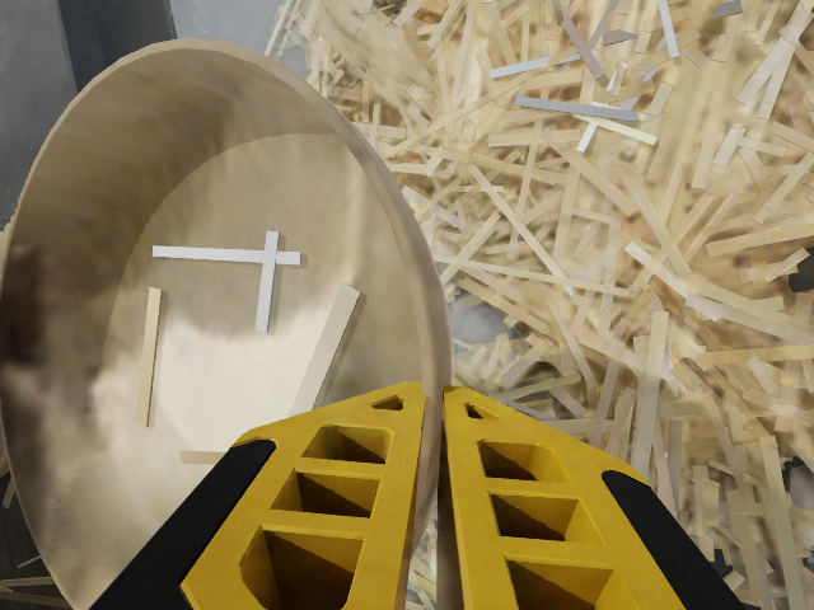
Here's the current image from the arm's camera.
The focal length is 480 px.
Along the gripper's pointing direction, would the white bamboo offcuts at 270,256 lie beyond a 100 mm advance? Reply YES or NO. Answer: NO.
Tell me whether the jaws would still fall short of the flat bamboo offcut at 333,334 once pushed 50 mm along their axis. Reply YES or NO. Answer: NO.
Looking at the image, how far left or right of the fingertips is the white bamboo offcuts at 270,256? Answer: 47 mm left.
